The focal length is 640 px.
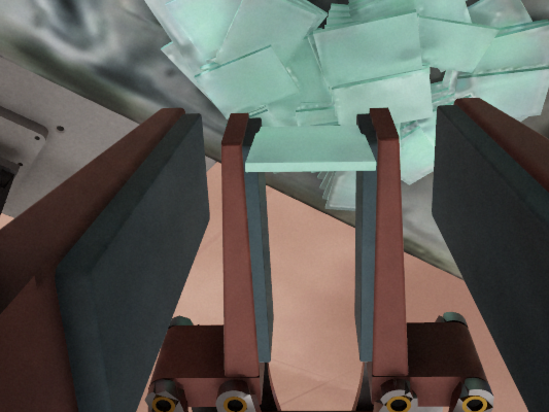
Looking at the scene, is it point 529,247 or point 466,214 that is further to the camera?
point 466,214

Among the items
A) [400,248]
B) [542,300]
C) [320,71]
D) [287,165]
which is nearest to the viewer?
[542,300]

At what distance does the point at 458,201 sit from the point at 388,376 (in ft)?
0.27

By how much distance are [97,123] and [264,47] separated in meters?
0.58

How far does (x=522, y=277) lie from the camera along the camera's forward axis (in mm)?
63

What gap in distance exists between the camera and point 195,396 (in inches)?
6.52

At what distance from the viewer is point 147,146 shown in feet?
0.28

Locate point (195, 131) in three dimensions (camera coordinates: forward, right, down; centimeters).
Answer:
(10.0, -1.3, -1.2)

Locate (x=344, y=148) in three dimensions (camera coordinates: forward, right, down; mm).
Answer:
(125, 14, -11)

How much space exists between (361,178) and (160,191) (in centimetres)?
7.3

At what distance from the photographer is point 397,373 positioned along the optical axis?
0.524 ft

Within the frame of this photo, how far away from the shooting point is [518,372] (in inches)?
2.56

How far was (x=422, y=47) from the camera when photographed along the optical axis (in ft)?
0.73

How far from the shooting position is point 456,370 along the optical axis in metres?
0.16

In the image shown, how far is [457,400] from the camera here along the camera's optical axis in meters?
0.16

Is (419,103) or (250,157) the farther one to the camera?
(419,103)

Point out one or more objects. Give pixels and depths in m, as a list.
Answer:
- green spacer (330, 143): 0.130 m
